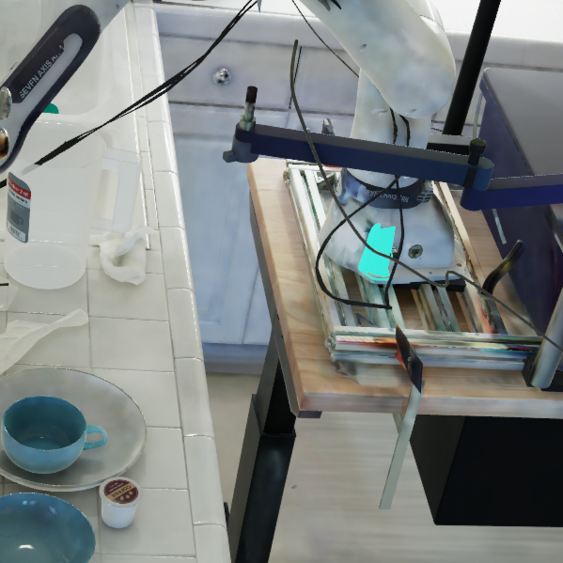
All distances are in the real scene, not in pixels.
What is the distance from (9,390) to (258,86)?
1281mm

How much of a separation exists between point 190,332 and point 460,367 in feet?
1.28

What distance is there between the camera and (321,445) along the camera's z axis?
3430mm

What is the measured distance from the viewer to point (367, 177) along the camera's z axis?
2.25 metres

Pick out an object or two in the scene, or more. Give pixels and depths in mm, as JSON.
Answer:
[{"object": "twisted off-white sheet", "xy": [3, 347], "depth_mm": 2070}, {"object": "crumpled white tissue", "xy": [120, 258], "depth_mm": 2266}, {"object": "coffee pod", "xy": [120, 510], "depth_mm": 1821}, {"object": "small blue cup", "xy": [61, 441], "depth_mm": 1932}]

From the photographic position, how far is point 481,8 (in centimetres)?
256.1

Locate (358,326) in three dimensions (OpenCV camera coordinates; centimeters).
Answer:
(10.9, 6.4, 222.3)

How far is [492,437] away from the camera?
2.42 m

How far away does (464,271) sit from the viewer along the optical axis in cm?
236.9

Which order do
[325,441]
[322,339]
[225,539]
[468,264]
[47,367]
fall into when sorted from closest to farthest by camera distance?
[225,539] < [47,367] < [322,339] < [468,264] < [325,441]

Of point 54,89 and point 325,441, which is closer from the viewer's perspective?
point 54,89

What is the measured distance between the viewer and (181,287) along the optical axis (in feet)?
7.38

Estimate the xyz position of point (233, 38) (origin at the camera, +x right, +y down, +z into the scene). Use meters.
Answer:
(-0.092, -0.469, 3.016)

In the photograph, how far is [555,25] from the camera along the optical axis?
10.548 ft

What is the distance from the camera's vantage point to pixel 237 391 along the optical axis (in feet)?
11.59

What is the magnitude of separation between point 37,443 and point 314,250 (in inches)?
23.82

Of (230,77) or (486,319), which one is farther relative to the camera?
(230,77)

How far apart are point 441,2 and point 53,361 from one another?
1.47 m
